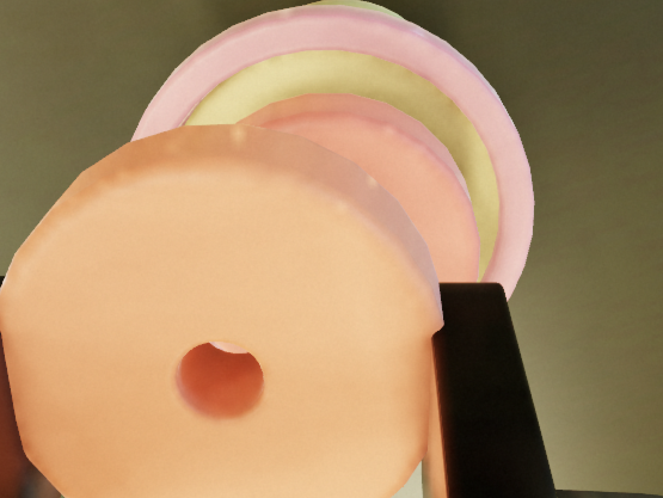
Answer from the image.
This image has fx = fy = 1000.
(1) What's the camera's distance to the orange disc @ (x=161, y=286)? Round it.
Solution: 8 centimetres.
(2) Figure out whether point (x=477, y=43) or point (x=505, y=142) is nearer the camera.
Solution: Point (x=505, y=142).
(3) How far would I have to move to get from point (x=387, y=151) to the orange disc @ (x=161, y=286) in a straight line? Round it.
Solution: 4 centimetres.
(4) In this picture, how far from the camera is point (x=351, y=467)? Round it.
Solution: 8 centimetres.
(5) What is the depth value of point (x=652, y=449)? Round it.
Solution: 21 centimetres.
